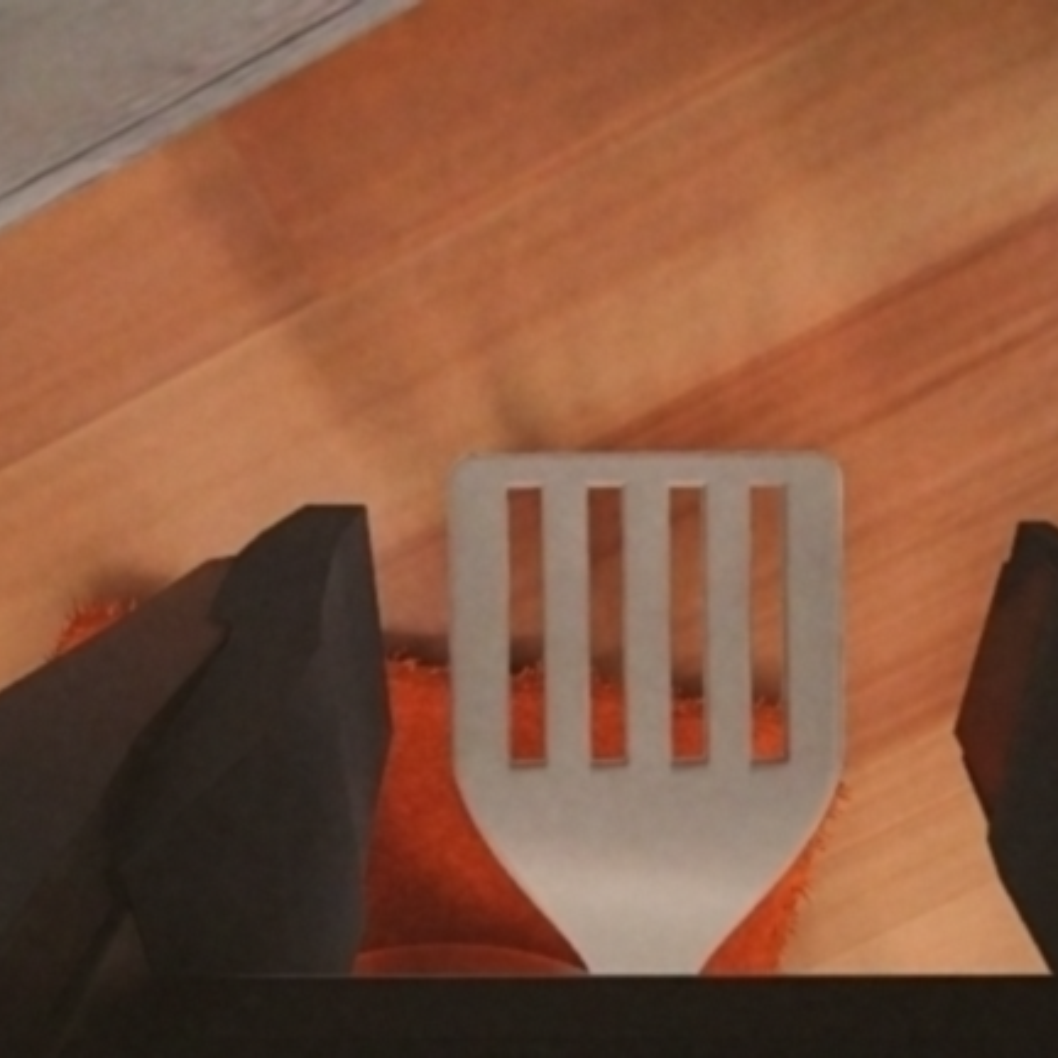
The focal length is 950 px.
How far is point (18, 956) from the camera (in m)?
0.035
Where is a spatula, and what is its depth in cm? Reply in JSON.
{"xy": [559, 831], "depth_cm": 7.9}
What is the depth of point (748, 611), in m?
0.080
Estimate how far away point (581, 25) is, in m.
0.096
